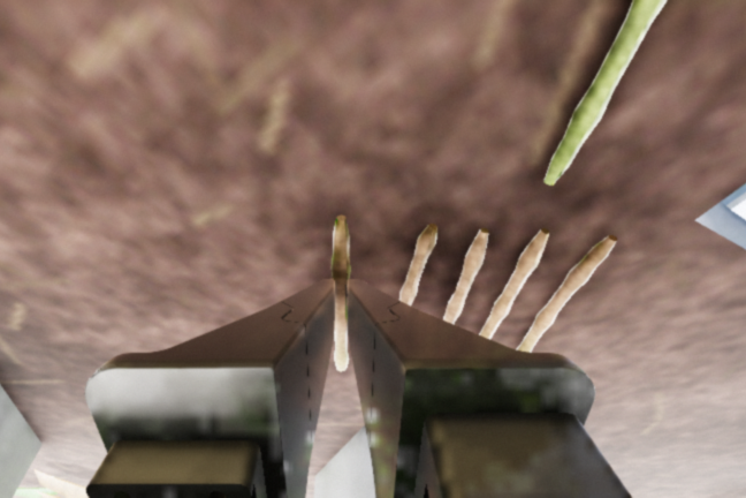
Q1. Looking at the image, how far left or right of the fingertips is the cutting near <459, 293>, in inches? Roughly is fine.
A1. 2 right

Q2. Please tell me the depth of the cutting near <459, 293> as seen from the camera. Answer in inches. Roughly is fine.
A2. 6

